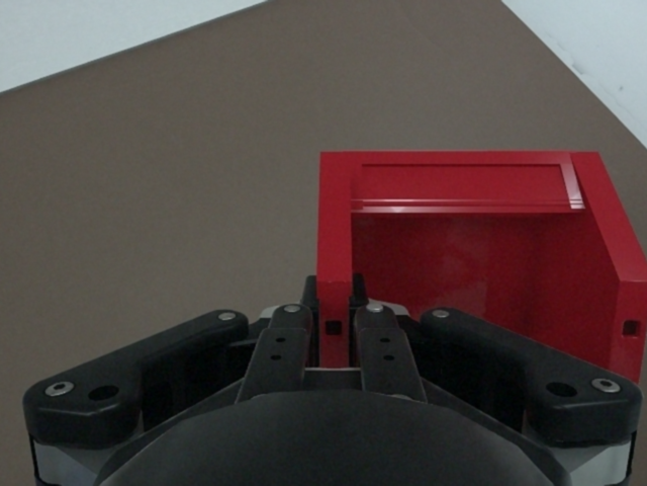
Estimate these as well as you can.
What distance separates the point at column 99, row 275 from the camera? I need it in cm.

It's roughly 34.6 cm from the lens.

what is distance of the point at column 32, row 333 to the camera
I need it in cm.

The depth is 32.5 cm.

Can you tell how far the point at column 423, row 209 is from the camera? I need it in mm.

Close to 186 mm.

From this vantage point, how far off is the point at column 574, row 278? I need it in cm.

That's 19.2 cm.

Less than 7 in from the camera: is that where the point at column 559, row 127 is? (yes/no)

No.

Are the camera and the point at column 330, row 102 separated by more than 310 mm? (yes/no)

Yes.

